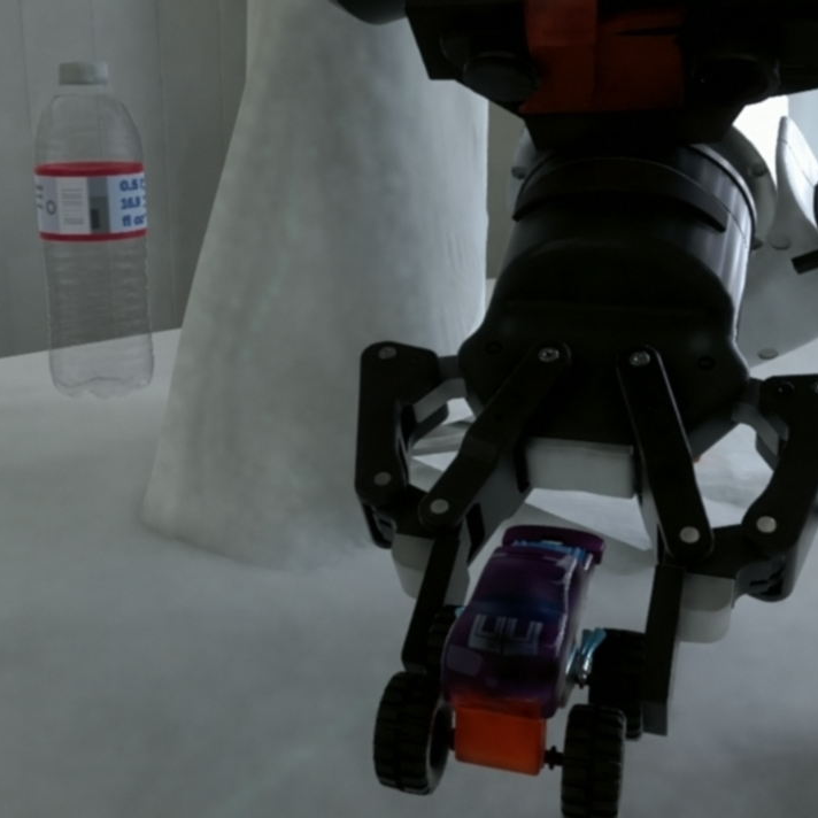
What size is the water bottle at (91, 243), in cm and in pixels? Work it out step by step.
True size ≈ 18.1 cm
Edges: (84, 85), (99, 398)
Size in the image = √((99 − 84)² + (398 − 85)²) = 313 px
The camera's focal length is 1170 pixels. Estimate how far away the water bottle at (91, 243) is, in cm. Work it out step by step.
Depth = focal length × true size / size in the image = 1170 × 18.1 / 313 = 67.7 cm
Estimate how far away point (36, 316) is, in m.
1.33
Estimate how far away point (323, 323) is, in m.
0.50
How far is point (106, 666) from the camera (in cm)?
38.7
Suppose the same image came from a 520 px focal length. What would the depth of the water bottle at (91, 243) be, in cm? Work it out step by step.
Depth = focal length × true size / size in the image = 520 × 18.1 / 313 = 30.1 cm
